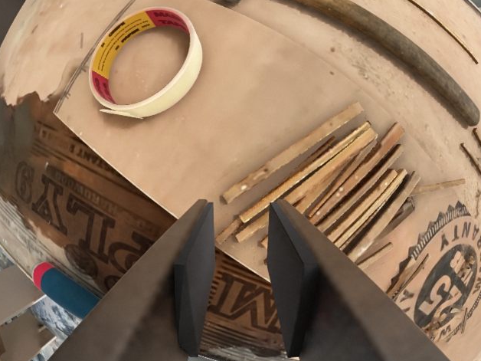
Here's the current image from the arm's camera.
Q: Tell me whether the hand should shift up or down, as the wrist camera sees it, to point at the wooden handled hammer @ 361,16.
A: up
Q: Find the offset of the masking tape roll @ 99,78 from the fingertip point, expressed in the gripper frame. Measure in cm. Use signs: + is right and down and forward.
A: [-11.0, -9.6, 6.5]
Q: If we only count the gripper's forward direction, how far is the wooden handled hammer @ 361,16 from the fingertips (cm)?
A: 7.1
Q: In the end effector's frame, what is the left/right and up/down move toward the wooden stick @ 397,284 (cm)? Use signs: + is right and down.
A: [13.0, 6.8]
Q: Which of the surface at 276,97 and the surface at 20,162 sits nearer to my fingertips?
A: surface at 276,97
Q: Compute the lateral displacement of the wooden handled hammer @ 361,16 from the center of the fingertips. Measure in cm. Use signs: + is right.
A: 10.2
Q: Can you tell me how I should move the hand, sideways, vertically and forward or back, to get to the surface at 80,168 (cm)? Use signs: + is right and down and forward.
A: [-15.3, -2.4, 9.2]
Q: Forward gap along the gripper's pointing direction between gripper tips and the wooden stick @ 397,284 (cm)?
A: 4.1
